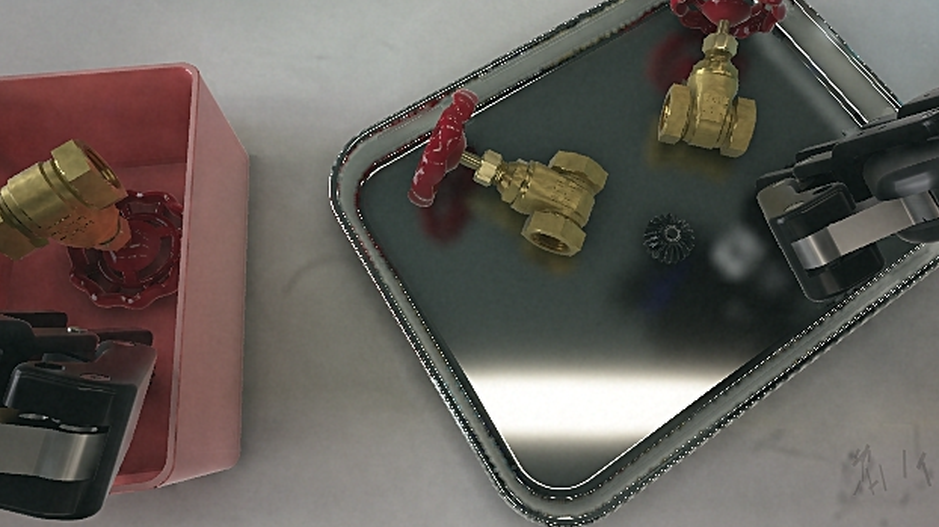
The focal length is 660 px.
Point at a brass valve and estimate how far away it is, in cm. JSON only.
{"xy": [578, 178], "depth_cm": 26.8}
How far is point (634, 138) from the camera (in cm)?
29.9
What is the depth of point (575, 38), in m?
0.305
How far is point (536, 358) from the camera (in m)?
0.263
